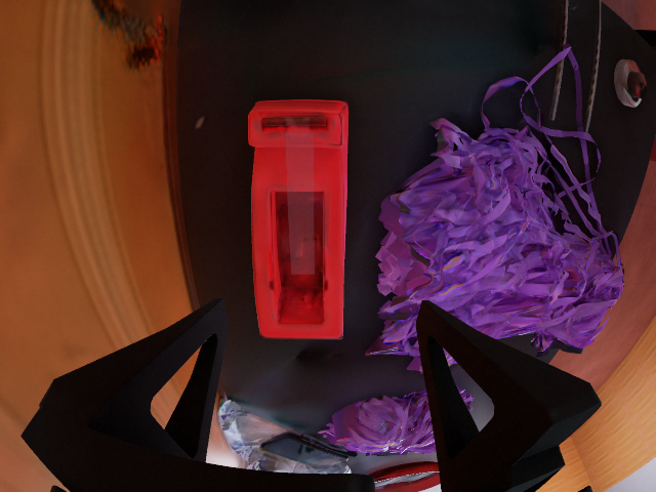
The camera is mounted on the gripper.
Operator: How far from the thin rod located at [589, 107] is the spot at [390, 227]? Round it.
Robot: That's roughly 0.22 metres.
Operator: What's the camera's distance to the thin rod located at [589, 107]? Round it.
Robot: Roughly 0.17 metres.
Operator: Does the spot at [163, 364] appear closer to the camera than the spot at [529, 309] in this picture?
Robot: yes
